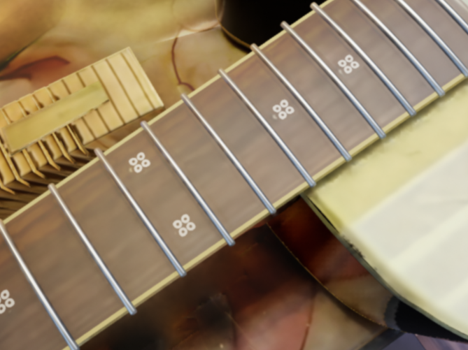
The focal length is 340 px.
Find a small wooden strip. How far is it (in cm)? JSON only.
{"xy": [73, 105], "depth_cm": 20.2}
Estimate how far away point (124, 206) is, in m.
0.12
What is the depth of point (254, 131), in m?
0.12
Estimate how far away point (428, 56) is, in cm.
12.6
